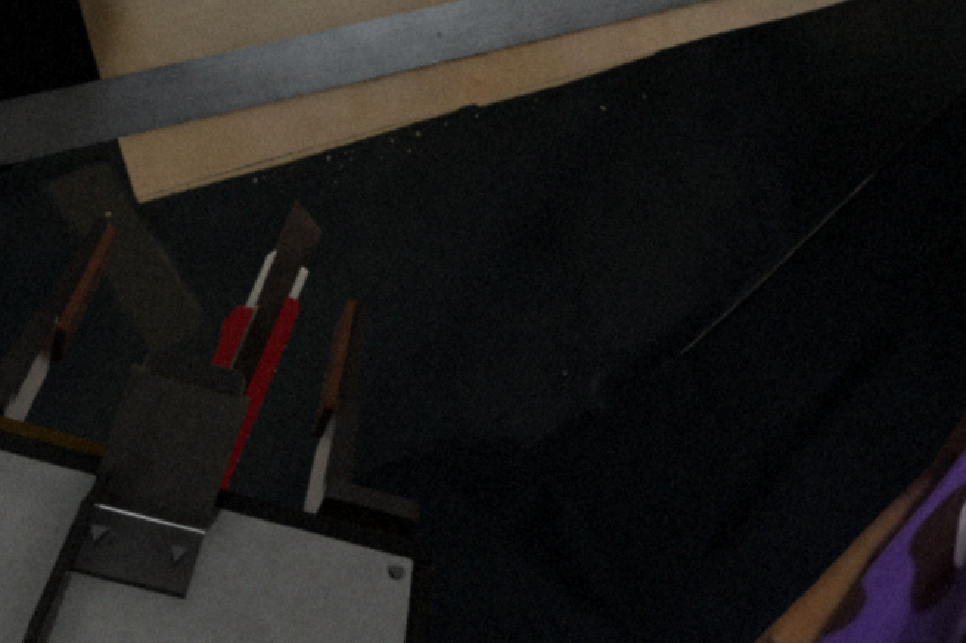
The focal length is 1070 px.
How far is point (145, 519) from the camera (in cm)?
24.6
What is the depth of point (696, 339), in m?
0.507
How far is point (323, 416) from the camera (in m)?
0.314
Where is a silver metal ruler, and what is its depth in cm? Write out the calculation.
Position in the image: (431, 44)
Opposite edges: (342, 26), (355, 82)
Apparent size = √((355 − 342)² + (82 − 26)²) = 57 px
Actual size ≈ 2.7 cm
Depth = focal length × actual size ÷ apparent size = 1070 × 2.7 ÷ 57 = 50.7 cm
